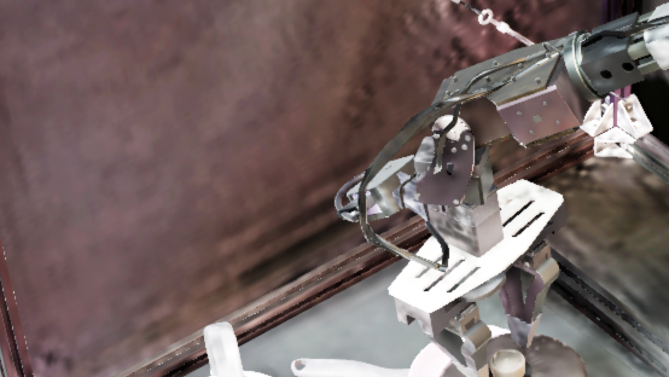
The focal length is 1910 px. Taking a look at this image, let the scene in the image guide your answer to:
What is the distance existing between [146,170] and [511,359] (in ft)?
1.00

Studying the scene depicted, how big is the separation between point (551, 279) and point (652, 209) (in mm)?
285

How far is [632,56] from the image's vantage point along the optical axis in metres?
1.19

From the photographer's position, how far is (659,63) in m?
1.18

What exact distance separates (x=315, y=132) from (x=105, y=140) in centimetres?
19.7

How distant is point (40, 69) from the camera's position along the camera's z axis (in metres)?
1.32

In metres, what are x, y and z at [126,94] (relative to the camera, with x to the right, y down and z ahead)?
(-0.150, -0.068, 1.375)

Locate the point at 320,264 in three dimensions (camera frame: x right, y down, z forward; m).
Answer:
(-0.012, 0.063, 1.600)

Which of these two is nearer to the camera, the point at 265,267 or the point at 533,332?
the point at 533,332

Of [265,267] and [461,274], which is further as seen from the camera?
[265,267]

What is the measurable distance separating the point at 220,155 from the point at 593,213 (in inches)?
14.24

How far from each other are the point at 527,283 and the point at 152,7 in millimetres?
421

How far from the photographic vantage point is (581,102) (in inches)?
47.71

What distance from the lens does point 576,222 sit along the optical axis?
1.63 metres

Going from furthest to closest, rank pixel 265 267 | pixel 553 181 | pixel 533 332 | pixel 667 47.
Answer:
pixel 553 181
pixel 265 267
pixel 533 332
pixel 667 47

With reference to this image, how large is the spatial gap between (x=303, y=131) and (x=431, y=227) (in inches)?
7.90

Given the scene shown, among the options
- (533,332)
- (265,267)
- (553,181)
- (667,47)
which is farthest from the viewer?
(553,181)

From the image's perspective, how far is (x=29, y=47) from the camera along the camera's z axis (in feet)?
4.28

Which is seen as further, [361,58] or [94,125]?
[361,58]

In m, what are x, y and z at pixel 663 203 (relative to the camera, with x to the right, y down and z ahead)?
(0.284, 0.013, 1.644)

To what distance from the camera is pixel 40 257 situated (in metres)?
1.40

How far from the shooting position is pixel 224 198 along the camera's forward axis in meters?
1.49

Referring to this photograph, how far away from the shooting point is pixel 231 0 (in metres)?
1.39
